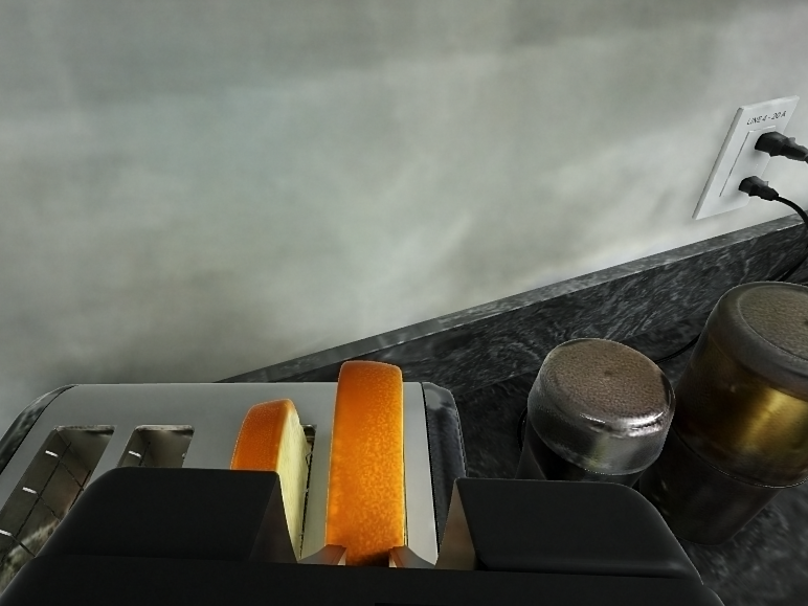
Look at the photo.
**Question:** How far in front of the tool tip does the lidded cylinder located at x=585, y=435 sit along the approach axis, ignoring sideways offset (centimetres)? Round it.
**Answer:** That'd be 13 centimetres.

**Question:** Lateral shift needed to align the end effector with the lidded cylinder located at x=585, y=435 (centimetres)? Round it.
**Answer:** It's 13 centimetres to the right.

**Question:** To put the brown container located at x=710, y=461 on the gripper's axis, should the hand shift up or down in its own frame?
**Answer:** It's down in the gripper's frame.

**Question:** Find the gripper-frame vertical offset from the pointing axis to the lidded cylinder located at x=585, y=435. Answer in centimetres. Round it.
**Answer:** You'd move 6 centimetres down.

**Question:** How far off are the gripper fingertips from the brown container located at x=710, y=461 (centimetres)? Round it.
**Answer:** My estimate: 29 centimetres.

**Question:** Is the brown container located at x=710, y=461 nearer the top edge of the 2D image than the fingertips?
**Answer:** Yes.

